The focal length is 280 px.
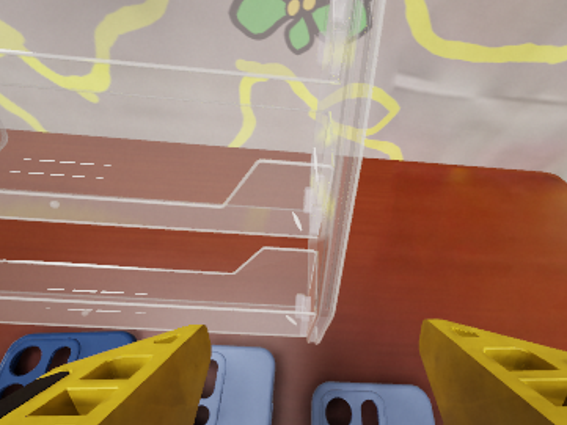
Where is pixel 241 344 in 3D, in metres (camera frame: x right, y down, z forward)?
(-0.026, 0.091, 0.188)

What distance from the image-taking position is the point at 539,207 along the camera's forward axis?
0.831ft

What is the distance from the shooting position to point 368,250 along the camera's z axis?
0.228 meters

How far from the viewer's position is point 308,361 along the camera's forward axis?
0.181m

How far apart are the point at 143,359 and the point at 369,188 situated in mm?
237

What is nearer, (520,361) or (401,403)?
(520,361)

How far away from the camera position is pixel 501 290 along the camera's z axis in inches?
8.11

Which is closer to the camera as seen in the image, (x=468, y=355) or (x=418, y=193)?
(x=468, y=355)

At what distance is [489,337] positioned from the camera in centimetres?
6.8

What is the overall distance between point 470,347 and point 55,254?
27.2cm

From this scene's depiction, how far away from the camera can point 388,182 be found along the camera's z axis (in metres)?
0.271

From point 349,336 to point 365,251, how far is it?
0.230 ft

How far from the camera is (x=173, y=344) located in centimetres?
7.8

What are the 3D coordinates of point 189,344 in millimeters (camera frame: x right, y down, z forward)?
(-26, 39, 81)

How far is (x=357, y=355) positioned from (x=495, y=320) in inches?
4.42

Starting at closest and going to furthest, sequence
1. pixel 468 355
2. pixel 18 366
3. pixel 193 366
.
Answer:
pixel 468 355
pixel 193 366
pixel 18 366

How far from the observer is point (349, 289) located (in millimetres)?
208

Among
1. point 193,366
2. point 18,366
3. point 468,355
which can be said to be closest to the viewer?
point 468,355

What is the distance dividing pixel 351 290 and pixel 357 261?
27 mm

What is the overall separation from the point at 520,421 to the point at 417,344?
159 millimetres

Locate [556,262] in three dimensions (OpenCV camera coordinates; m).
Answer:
(0.243, 0.046, 0.220)

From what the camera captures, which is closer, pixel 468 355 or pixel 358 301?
pixel 468 355

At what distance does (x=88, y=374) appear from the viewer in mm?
66
